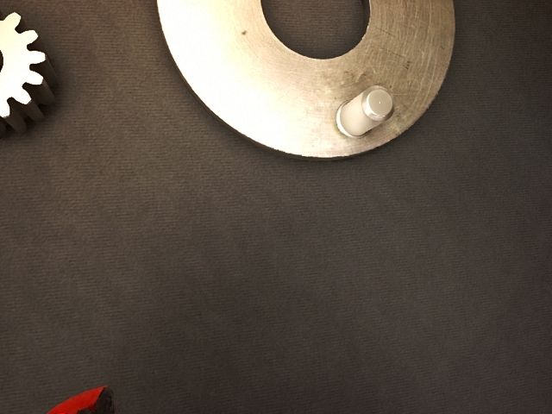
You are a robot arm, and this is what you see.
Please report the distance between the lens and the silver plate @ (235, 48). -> About 213 mm
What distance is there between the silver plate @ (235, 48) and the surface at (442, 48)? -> About 98 mm
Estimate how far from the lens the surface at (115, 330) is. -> About 199 mm
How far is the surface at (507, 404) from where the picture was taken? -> About 238 mm
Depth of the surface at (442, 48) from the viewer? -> About 238 mm
